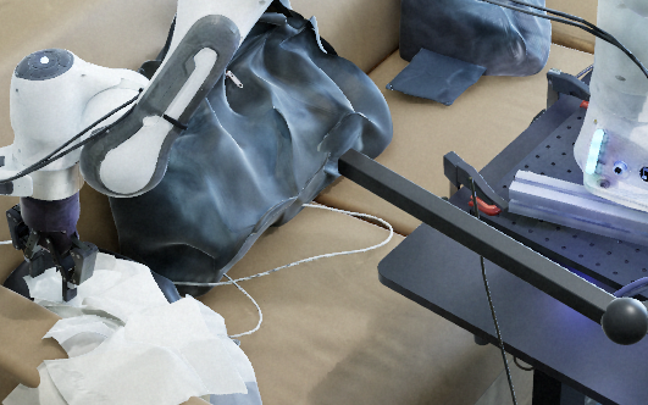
[request] Is the surface at [112, 221] farther from the camera than the surface at [6, 333]? (Y/N)
[reply] Y
[request] Camera distance of the surface at [212, 166]? Answer in a sentence.
[reply] The camera is 2.25 m from the surface at [212, 166].
[request] How far into the scene is the surface at [245, 182], counting from the camera? Tell me briefly.
[reply] Somewhere near 2.33 m.
